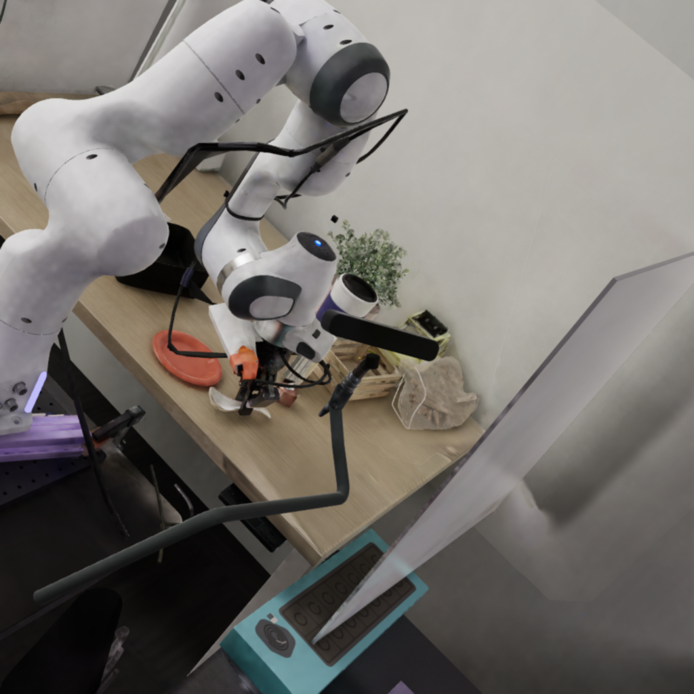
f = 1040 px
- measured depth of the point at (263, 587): 2.1 meters
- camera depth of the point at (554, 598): 2.3 meters
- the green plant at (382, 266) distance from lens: 2.2 meters
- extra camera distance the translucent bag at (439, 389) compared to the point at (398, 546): 0.6 meters
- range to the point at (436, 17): 2.2 meters
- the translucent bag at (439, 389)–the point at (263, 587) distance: 0.5 meters
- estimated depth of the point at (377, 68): 1.2 meters
